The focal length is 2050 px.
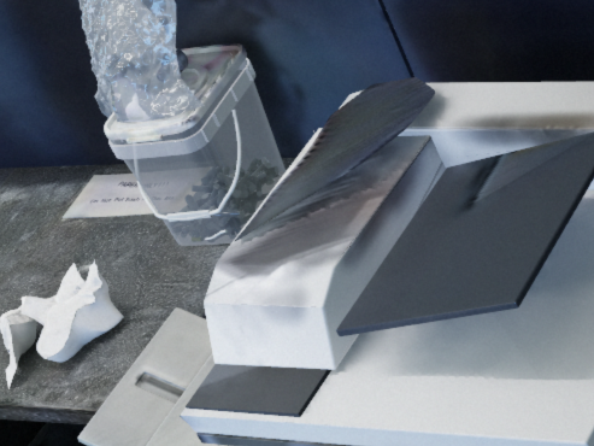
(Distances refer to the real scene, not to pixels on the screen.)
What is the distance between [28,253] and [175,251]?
330mm

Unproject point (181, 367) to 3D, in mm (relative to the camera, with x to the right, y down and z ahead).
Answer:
(-173, 216, 3066)

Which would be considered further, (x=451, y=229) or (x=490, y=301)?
(x=451, y=229)

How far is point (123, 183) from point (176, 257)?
318 millimetres

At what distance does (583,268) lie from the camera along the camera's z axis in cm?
259.6

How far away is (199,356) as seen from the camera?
3.082 metres

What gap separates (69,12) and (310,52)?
1.546 feet

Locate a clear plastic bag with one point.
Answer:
(135,93)

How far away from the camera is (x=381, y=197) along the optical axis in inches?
106.88

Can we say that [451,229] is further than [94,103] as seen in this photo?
No

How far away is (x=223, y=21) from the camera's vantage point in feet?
11.073

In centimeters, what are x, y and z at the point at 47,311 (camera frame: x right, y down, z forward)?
(-39.9, 14.2, 327.2)

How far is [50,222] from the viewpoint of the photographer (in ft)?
12.042

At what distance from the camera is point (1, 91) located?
3.762 metres

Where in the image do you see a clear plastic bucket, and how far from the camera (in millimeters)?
[233,160], 3323 millimeters

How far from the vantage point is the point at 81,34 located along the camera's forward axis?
140.08 inches

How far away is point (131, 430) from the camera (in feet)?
9.775

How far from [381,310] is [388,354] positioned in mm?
101

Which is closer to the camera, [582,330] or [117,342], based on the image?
[582,330]
